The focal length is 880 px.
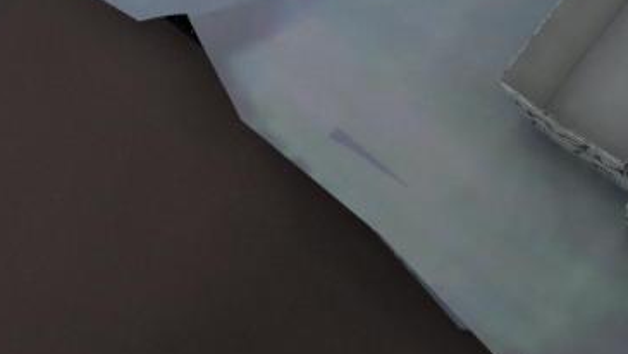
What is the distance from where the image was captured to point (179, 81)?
42.9 cm

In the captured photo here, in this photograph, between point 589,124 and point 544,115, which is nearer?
point 544,115

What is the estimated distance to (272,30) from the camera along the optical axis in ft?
1.269

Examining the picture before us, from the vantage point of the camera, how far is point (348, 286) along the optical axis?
37.8 centimetres

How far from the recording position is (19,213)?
450 millimetres

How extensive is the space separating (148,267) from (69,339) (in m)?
0.053

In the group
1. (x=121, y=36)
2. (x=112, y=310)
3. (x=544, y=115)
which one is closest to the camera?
(x=544, y=115)

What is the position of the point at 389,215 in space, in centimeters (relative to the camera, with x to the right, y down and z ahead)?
(2.9, 1.5, 33.4)

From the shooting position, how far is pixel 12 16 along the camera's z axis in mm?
478

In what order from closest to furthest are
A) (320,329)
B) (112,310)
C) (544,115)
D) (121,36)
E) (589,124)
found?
(544,115), (589,124), (320,329), (112,310), (121,36)

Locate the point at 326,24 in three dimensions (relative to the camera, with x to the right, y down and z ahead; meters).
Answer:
(0.005, -0.069, 0.394)

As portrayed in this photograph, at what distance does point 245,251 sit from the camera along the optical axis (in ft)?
1.308

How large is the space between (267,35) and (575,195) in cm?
14.7

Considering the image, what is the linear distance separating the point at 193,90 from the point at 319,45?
0.074 metres

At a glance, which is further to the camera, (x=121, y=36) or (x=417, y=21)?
(x=121, y=36)

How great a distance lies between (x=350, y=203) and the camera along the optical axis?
1.109ft

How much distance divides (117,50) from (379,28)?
14.2 cm

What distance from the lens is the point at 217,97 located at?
419 millimetres

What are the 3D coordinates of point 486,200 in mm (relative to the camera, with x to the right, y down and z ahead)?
(66, 9, 337)

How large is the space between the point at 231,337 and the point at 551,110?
0.555ft

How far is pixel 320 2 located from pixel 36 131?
0.549ft

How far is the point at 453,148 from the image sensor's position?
35.1 centimetres

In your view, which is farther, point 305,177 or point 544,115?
point 305,177
